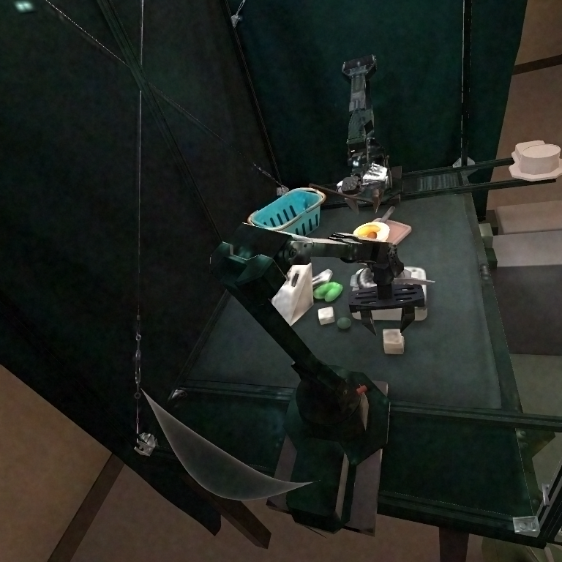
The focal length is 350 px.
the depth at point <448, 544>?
About 0.7 metres.
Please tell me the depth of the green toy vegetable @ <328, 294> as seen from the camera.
Close to 1.0 metres.
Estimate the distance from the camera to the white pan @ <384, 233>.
Roughly 1.1 metres.
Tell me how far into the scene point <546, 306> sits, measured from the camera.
Maybe 1.3 metres.
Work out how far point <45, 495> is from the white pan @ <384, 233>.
Around 1.6 metres.
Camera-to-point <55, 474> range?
It's roughly 1.4 metres from the lens.
